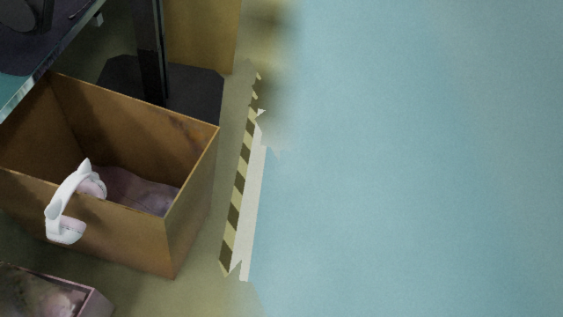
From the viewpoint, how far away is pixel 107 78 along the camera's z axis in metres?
1.51

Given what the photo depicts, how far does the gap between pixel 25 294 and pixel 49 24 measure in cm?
75.9

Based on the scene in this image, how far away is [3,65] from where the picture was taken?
799 mm

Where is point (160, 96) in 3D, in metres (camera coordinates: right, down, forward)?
(-0.554, -0.284, 1.394)

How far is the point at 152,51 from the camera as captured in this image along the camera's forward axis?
1.20 meters

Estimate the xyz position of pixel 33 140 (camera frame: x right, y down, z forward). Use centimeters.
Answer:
(-86.4, -6.3, 106.2)

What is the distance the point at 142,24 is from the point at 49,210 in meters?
0.73

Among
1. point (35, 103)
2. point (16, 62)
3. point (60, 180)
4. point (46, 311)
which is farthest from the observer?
point (60, 180)

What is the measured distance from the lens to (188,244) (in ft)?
4.26

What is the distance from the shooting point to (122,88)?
59.16 inches

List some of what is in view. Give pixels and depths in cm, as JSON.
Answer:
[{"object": "white pink headphones", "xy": [90, 183], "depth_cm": 87.0}]

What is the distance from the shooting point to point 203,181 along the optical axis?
109.7cm

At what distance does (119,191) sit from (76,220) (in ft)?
1.74

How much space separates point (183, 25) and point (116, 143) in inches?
35.32

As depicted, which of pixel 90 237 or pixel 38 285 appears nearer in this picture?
pixel 38 285

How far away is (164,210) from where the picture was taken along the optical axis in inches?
51.17

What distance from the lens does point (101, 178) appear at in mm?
1294

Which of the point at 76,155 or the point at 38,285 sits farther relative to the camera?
the point at 76,155
